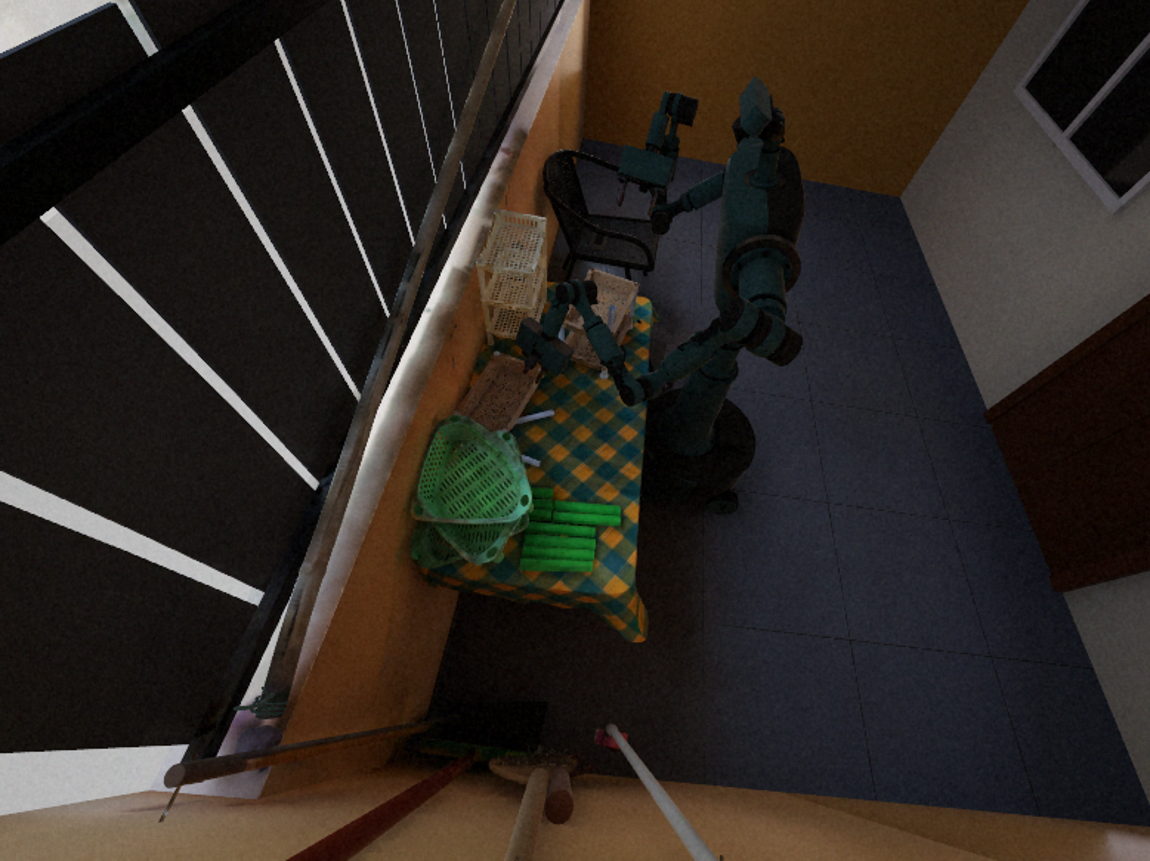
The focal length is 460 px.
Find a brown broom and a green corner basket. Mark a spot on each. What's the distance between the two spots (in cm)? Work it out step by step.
Brown broom: pixel (522, 844), depth ≈ 42.8 cm
Green corner basket: pixel (473, 430), depth ≈ 116.4 cm
Difference in the image plane ≈ 50.6 cm
Depth difference = 116.4 - 42.8 = 73.6 cm
Straight-line distance = √(difference in the image plane² + depth difference²) = √(50.6² + 73.6²) = 89.3 cm
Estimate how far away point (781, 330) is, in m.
0.870
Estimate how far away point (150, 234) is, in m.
0.487
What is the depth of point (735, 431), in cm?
187.8
